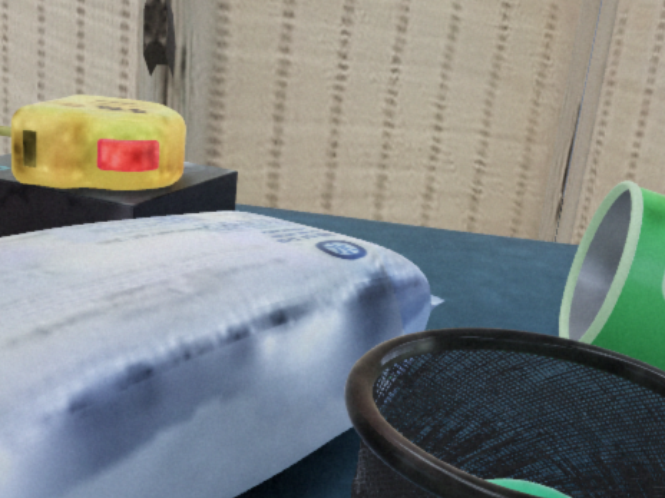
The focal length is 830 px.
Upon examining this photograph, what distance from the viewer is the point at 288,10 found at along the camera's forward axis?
2.499 feet

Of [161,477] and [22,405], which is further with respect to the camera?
[161,477]

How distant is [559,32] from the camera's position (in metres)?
0.938

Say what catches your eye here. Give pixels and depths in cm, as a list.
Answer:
- yellow tape measure (118, 158): 37.0 cm

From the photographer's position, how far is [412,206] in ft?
2.955

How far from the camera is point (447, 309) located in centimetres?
49.9

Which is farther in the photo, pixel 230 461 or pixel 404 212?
pixel 404 212

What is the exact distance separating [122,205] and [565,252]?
0.411 metres

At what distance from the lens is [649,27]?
2.894ft

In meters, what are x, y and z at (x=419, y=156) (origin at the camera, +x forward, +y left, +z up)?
(0.886, -0.092, 0.098)

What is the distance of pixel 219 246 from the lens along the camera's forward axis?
28.9 cm

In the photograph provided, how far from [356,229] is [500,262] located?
11.9 cm

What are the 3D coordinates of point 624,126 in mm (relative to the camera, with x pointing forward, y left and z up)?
(918, -324, 136)

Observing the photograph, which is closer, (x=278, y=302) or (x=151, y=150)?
(x=278, y=302)

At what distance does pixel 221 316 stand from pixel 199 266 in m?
0.025

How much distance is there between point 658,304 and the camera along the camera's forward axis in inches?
10.37

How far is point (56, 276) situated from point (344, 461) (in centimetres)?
13.5

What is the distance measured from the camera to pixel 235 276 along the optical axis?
264mm
